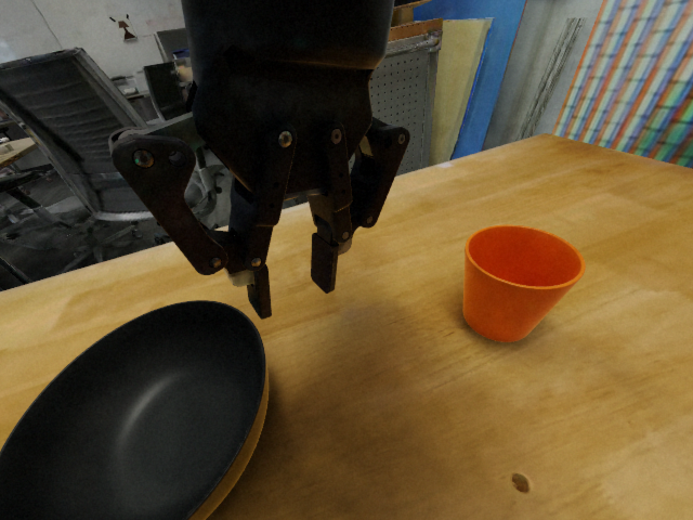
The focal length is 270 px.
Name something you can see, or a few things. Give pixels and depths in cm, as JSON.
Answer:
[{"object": "chair", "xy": [62, 80], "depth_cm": 82.0}, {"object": "orange cup", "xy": [523, 274], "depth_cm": 26.4}]

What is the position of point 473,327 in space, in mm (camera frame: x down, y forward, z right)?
(63, 262, 117)

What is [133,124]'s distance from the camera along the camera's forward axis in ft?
3.134

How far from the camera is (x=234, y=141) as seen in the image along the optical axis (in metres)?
0.099

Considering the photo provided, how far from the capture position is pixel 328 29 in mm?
78

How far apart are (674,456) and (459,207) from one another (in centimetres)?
32.3

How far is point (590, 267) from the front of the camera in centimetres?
31.6

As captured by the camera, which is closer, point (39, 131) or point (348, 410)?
point (348, 410)

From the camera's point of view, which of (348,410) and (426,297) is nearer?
(348,410)

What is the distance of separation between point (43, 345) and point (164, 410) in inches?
8.69

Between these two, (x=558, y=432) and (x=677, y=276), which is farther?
(x=677, y=276)

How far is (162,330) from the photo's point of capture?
0.244 meters

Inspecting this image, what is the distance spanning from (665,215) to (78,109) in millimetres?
1543

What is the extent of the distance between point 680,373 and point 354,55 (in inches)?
12.72

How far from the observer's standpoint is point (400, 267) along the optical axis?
0.345m

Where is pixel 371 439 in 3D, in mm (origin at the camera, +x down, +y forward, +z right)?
(134, 205, 18)

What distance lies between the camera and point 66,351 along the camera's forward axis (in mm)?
290

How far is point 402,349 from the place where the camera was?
25.9cm
